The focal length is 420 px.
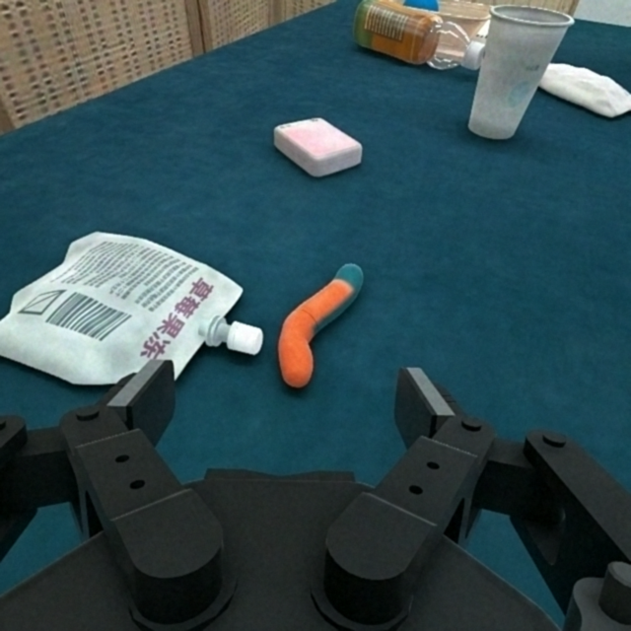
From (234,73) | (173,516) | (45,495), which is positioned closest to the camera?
(173,516)

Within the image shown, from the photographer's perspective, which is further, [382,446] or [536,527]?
[382,446]

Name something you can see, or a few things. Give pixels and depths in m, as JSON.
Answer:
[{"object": "white container", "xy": [529, 31], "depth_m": 0.374}, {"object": "clear bottle", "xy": [439, 43], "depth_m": 0.571}]

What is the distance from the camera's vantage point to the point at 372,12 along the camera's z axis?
614 millimetres

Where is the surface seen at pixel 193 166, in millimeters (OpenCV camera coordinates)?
(-111, -136, 379)

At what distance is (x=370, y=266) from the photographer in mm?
293

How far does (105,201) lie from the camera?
1.090 ft

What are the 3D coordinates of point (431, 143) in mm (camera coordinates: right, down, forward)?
(122, -181, 438)

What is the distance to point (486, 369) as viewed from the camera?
9.28 inches

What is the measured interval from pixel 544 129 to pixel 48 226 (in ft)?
1.686

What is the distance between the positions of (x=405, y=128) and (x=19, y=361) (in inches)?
16.60

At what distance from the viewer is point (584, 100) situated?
0.522m

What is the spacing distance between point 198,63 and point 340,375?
0.549 m

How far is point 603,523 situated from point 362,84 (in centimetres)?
59.0

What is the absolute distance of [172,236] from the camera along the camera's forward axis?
30.6cm

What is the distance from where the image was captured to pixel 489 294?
279 millimetres

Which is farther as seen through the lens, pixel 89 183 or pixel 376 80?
pixel 376 80

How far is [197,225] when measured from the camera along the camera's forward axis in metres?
0.317
